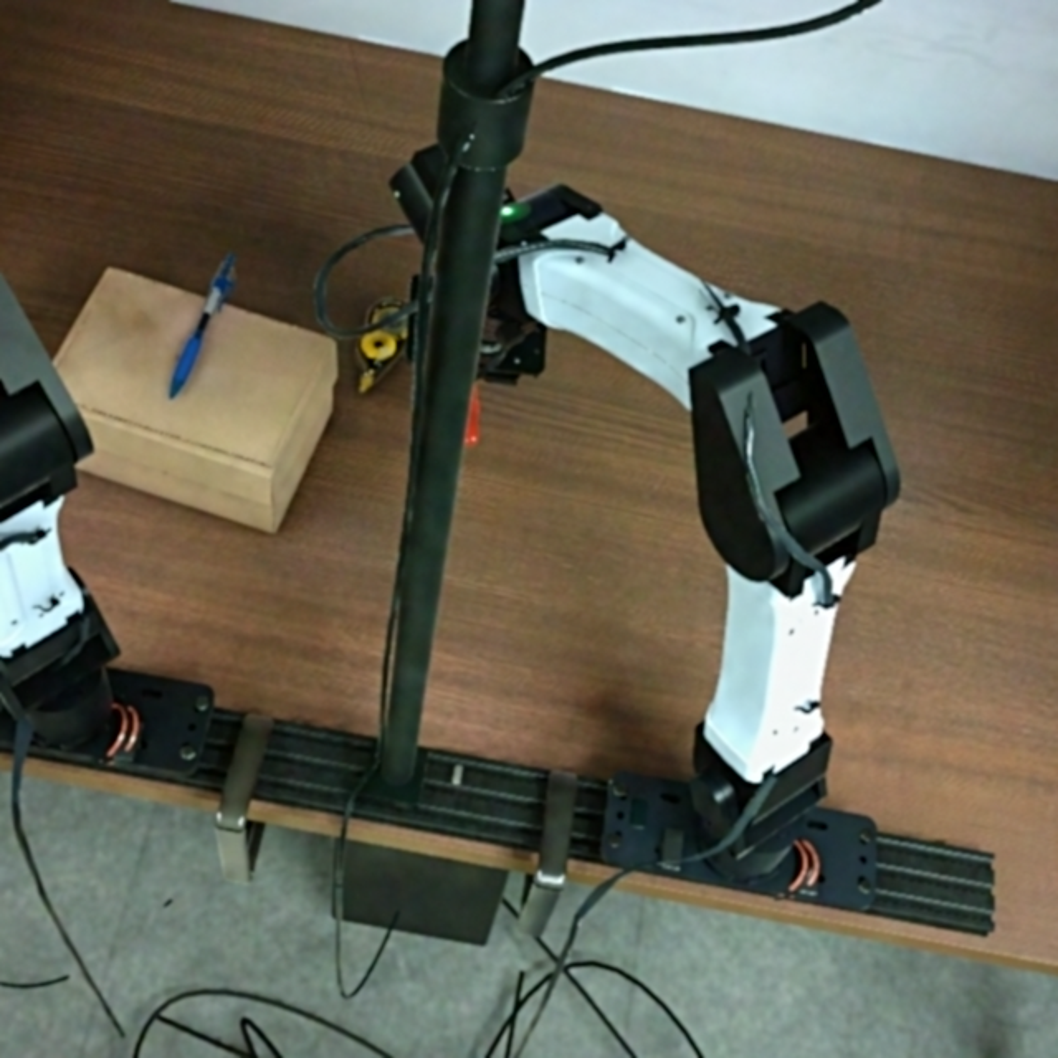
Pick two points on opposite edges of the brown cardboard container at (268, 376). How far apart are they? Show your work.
Real size: about 21.4 cm
Edge pixels: (56, 355), (317, 440)
Size in the image = sqrt((317 - 56)^2 + (440 - 355)^2) = 274 px
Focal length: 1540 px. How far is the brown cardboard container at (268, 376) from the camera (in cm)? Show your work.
Depth = focal length * real size / size in the image = 1540 * 21.4 / 274 = 120.3 cm
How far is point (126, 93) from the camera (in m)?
1.474
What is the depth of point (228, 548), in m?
1.240
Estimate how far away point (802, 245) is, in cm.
147.4
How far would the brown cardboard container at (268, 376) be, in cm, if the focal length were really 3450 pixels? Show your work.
Depth = focal length * real size / size in the image = 3450 * 21.4 / 274 = 269.5 cm
